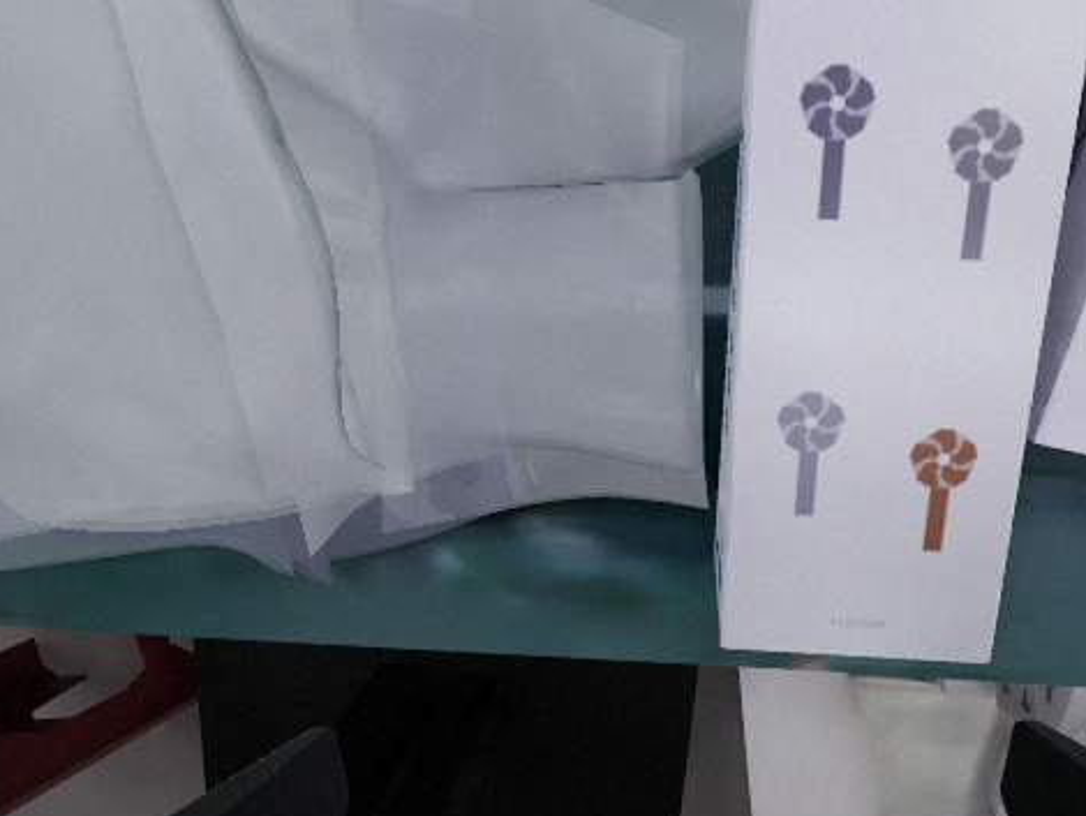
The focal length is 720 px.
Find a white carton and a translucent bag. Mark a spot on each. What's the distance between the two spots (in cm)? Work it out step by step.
White carton: pixel (874, 246), depth ≈ 16.4 cm
Translucent bag: pixel (1, 553), depth ≈ 26.5 cm
Gap across the image ≈ 30.1 cm
Depth gap = 26.5 - 16.4 = 10.1 cm
Distance = √(gap across the image² + depth gap²) = √(30.1² + 10.1²) = 31.7 cm
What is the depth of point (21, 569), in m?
0.278
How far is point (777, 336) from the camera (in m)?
0.171
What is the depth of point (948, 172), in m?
0.160
